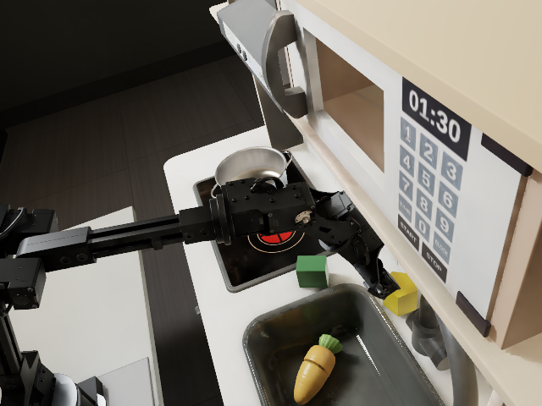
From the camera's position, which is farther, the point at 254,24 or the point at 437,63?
the point at 254,24

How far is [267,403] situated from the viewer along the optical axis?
0.492 meters

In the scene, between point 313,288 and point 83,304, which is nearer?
point 313,288

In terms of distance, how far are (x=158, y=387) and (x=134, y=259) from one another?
0.286 metres

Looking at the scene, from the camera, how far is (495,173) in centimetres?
17.6

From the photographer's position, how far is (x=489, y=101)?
0.512ft

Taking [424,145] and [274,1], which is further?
[274,1]

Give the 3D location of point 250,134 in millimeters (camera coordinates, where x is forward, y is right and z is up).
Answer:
(915, -43, 141)

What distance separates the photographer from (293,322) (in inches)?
23.17

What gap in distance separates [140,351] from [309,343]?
297mm

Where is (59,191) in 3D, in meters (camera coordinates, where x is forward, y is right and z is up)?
(1.897, -0.909, 0.049)

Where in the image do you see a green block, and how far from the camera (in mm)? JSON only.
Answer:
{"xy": [306, 265], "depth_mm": 585}

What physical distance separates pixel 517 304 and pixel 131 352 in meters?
0.657

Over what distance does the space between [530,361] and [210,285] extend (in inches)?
18.64

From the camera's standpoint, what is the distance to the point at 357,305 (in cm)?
59.1

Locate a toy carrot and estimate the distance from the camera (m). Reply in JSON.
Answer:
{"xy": [310, 370], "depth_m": 0.541}

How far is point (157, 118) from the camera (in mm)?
2219

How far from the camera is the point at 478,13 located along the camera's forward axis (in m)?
0.211

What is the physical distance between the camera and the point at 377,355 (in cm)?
56.8
